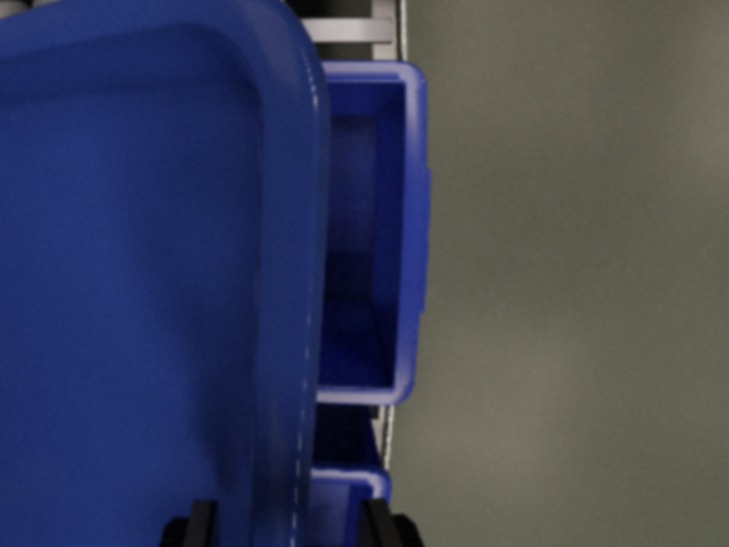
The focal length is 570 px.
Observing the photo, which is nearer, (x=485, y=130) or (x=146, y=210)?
(x=146, y=210)

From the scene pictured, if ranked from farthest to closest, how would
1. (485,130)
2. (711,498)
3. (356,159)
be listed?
(711,498) → (485,130) → (356,159)

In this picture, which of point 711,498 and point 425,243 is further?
point 711,498

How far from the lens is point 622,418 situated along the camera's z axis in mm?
937

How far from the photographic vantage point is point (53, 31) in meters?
0.12

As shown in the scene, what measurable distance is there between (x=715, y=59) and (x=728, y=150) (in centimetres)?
14.9

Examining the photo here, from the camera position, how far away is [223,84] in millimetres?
130

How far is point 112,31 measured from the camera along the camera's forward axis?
0.361 ft

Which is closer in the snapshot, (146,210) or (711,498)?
(146,210)

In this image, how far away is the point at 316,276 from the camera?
10.4 centimetres

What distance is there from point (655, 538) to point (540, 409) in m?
0.42

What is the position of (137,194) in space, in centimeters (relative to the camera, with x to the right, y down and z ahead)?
(-6.4, -2.2, 15.1)

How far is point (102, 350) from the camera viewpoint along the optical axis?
171mm

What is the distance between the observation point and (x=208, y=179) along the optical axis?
5.53 inches

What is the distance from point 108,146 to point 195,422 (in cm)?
8.7

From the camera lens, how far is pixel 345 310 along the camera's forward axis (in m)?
0.73

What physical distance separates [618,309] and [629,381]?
0.14 meters

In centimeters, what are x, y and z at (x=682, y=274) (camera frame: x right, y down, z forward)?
(54.3, 1.1, 86.5)

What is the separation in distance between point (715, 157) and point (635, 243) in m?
0.20

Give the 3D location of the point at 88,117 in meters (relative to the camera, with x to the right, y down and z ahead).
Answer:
(-0.083, -0.047, 0.153)

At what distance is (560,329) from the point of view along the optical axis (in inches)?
36.34

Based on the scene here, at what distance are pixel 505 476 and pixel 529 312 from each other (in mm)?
320

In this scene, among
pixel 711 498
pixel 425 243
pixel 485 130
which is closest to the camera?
pixel 425 243
